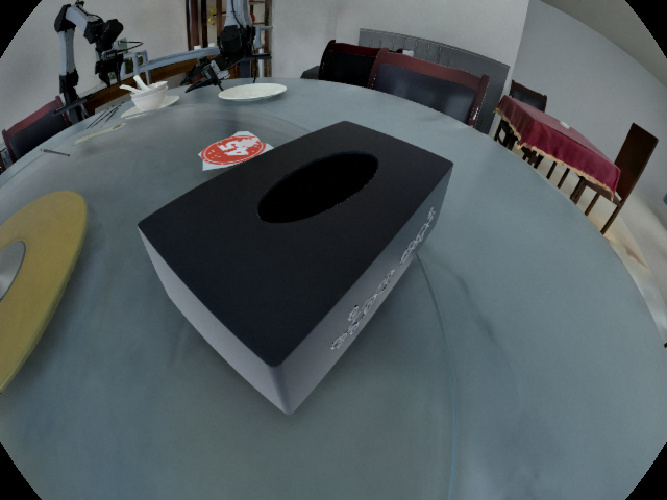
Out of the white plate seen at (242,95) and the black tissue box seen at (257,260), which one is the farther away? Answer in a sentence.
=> Between the white plate seen at (242,95) and the black tissue box seen at (257,260), the one lying at greater depth is the white plate.
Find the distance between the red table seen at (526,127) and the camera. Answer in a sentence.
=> The red table seen at (526,127) has a depth from the camera of 118.0 centimeters.
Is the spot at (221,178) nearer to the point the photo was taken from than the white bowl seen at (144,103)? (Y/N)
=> Y
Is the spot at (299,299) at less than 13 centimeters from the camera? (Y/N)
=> Y
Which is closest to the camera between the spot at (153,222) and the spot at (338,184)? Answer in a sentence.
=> Between the spot at (338,184) and the spot at (153,222), the nearer to the camera turns out to be the spot at (153,222).
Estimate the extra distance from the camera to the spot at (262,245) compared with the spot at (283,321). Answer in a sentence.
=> Along the optical axis, the spot at (262,245) lies beyond the spot at (283,321) by 2.3 centimeters.
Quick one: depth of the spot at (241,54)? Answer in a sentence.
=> From the lens, the spot at (241,54) is about 59.5 centimeters away.
